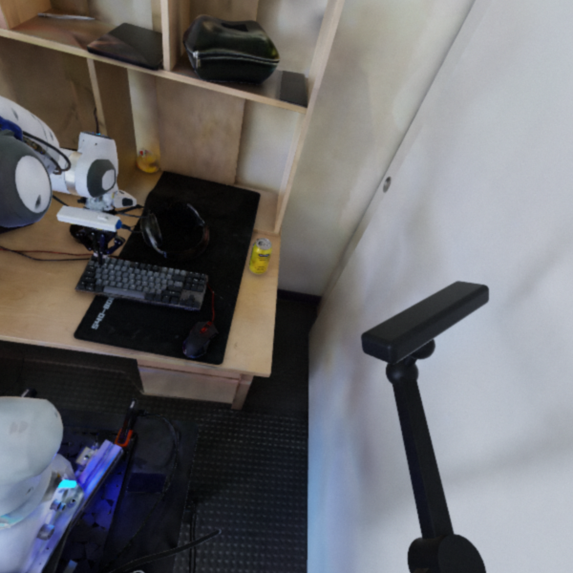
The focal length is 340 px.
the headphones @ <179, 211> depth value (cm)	116
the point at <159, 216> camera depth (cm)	124
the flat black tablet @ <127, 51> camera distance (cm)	89
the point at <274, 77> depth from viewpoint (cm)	104
